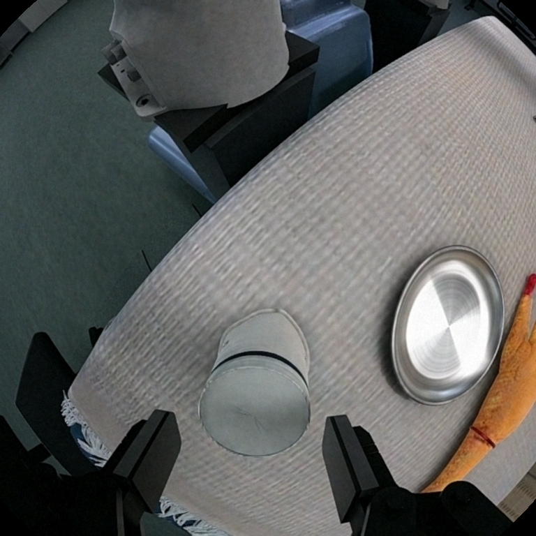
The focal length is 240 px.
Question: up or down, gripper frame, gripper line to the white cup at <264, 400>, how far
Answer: up by 0.5 centimeters

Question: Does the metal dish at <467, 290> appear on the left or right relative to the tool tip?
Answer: right

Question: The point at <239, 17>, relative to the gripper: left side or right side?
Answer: left

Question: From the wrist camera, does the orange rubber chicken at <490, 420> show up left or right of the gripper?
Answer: right

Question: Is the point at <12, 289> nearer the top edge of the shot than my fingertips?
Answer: yes

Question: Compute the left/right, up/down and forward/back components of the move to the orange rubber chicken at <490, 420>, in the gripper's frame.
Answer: right by 22.3 centimeters; down by 8.9 centimeters; forward by 4.6 centimeters

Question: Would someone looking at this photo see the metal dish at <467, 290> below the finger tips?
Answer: no

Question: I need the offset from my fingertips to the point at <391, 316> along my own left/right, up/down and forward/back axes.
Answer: right by 10.5 centimeters; up by 1.6 centimeters; forward by 9.9 centimeters

